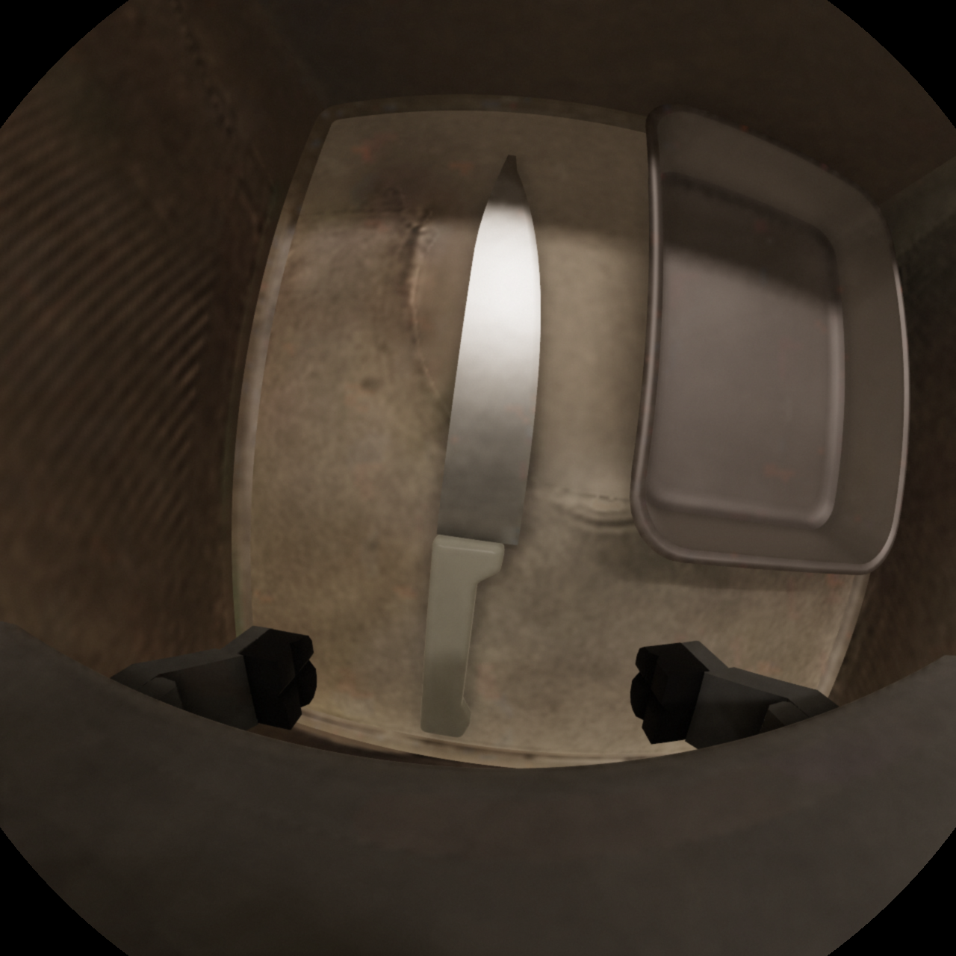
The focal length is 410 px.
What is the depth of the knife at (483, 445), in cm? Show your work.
True size ≈ 4.2 cm
Edges: (447, 441), (530, 452)
Size in the image = sqrt((530 - 447)^2 + (452 - 441)^2) = 84 px
Distance from the camera = focal length * true size / size in the image = 410 * 4.2 / 84 = 20.5 cm
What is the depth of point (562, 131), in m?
0.20
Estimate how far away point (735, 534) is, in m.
0.18
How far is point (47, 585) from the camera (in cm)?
8.9
